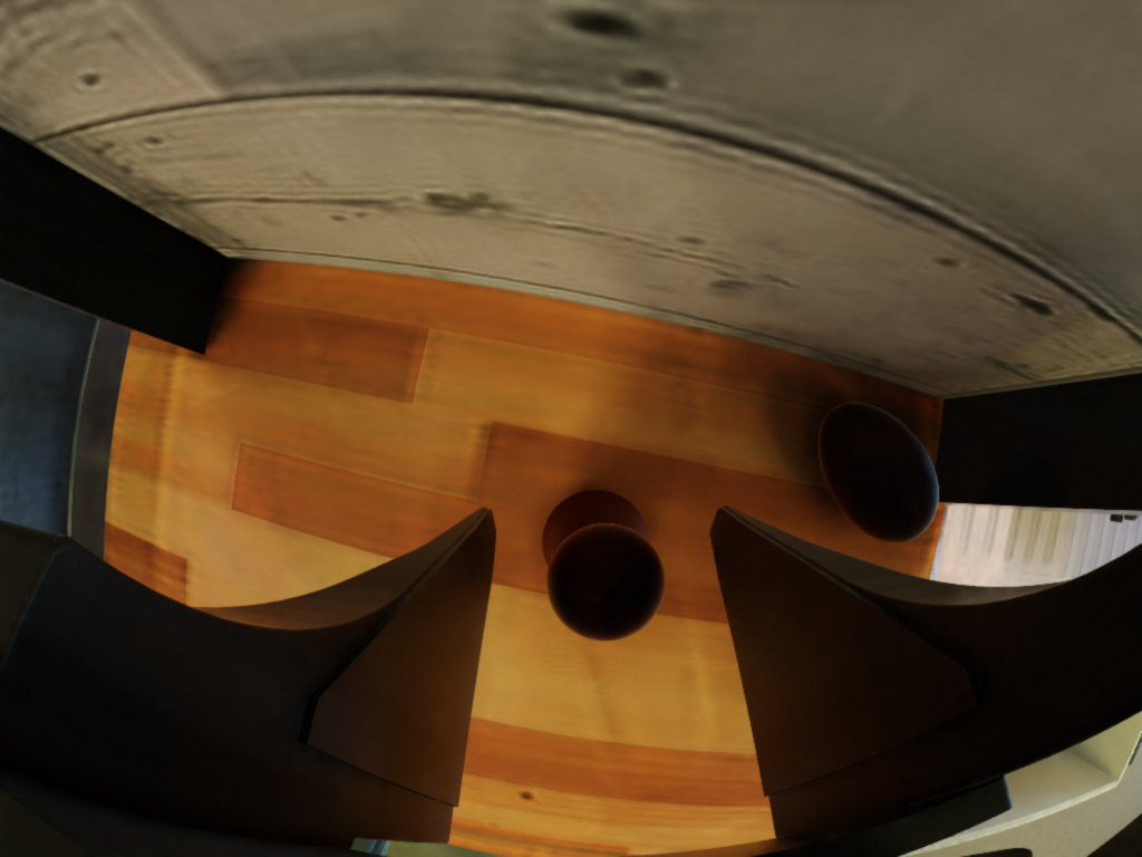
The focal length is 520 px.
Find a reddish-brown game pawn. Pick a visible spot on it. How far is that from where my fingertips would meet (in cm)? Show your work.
Where the fingertips would meet: pixel (605, 520), depth ≈ 13.0 cm
Reddish-brown game pawn: pixel (579, 554), depth ≈ 12.2 cm
Ahead = object depth − fingertip depth = 12.2 − 13.0 = -0.8 cm
Right of the fingertips ≈ -0.7 cm
Down from the fingertips ≈ 0.7 cm
Distance = √(ahead² + right² + down²) = √((-0.8)² + (-0.7)² + 0.7²) = 1.3 cm
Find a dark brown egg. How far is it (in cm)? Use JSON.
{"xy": [861, 435], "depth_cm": 15.9}
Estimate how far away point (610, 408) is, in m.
0.191
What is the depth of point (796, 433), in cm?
19.1
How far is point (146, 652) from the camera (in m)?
0.021
